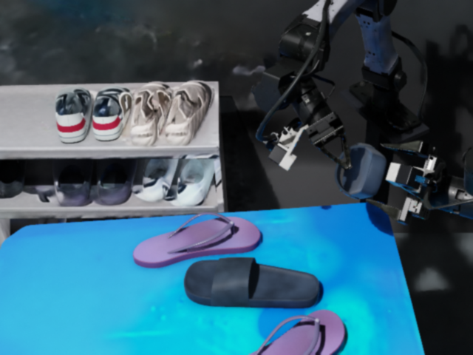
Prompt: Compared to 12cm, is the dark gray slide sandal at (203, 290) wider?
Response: no

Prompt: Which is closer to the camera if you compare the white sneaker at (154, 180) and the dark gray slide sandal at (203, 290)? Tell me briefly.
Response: The dark gray slide sandal is nearer the lens.

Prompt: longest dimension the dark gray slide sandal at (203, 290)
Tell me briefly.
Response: About 26cm.

